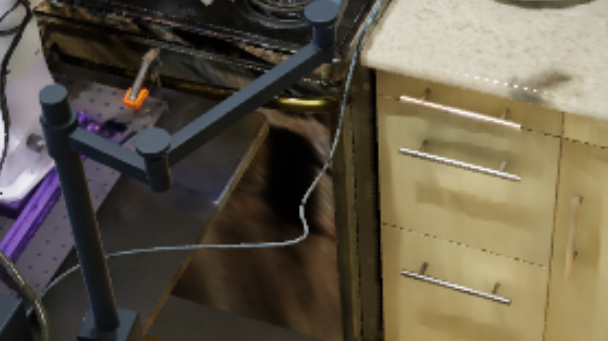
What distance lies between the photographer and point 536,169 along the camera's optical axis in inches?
100.84

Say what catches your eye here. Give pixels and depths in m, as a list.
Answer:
- drawer [460,162]: 2.575 m

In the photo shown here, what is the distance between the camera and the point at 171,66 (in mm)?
2553

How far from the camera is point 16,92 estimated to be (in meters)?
2.210

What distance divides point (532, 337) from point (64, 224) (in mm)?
998

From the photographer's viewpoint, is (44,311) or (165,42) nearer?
(44,311)

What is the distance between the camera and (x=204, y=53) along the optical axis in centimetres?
251.2

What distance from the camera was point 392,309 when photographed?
2969 mm

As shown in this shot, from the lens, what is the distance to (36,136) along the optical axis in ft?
7.338

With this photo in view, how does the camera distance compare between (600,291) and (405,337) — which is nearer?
(600,291)

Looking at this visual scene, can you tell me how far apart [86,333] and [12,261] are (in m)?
0.207

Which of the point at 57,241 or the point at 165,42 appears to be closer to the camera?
the point at 57,241

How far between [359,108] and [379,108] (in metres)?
0.059

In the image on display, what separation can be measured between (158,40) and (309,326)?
64.7 cm

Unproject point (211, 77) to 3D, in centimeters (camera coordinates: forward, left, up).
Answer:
(253.3, 14.9, 14.9)

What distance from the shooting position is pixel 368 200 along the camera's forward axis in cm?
274.1

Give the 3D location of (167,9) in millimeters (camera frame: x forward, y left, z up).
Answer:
(2534, 219, 257)

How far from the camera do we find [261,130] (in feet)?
7.792
